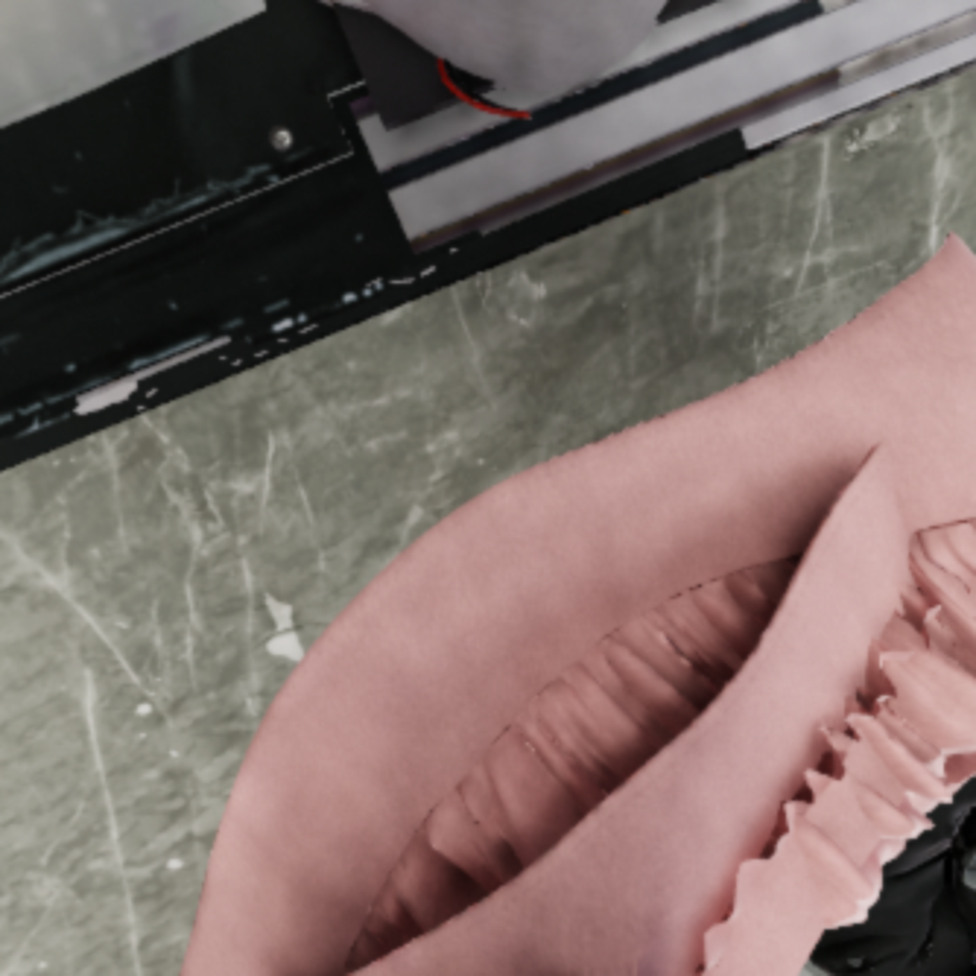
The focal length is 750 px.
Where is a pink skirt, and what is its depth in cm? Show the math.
Position in the image: (632, 726)
Edge pixels: (371, 578), (818, 939)
Size in pixels = √((818 − 371)² + (939 − 578)²) = 575 px
Actual size ≈ 10.0 cm
Depth = focal length × actual size ÷ size in pixels = 750 × 10.0 ÷ 575 = 13.0 cm
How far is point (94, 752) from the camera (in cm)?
38.7
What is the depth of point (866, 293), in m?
0.368
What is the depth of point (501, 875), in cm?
12.3
